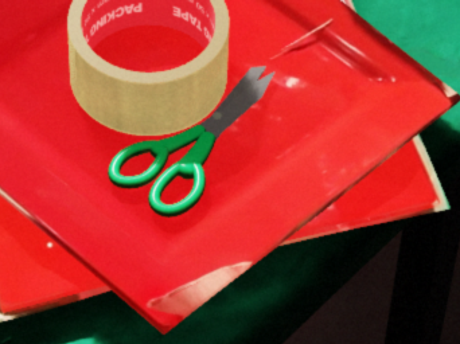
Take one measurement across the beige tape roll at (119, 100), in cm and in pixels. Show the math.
True size ≈ 8.9 cm
Edges: (70, 67), (226, 67)
Size in the image = 226 - 70 = 156 px
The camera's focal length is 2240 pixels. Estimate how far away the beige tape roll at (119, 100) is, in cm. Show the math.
Distance from the camera = focal length × true size / size in the image = 2240 × 8.9 / 156 = 127.8 cm
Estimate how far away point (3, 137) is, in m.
1.26
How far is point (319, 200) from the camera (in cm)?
123.0
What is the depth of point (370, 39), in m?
1.30
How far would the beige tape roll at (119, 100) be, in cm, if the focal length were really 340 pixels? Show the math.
Distance from the camera = focal length × true size / size in the image = 340 × 8.9 / 156 = 19.4 cm
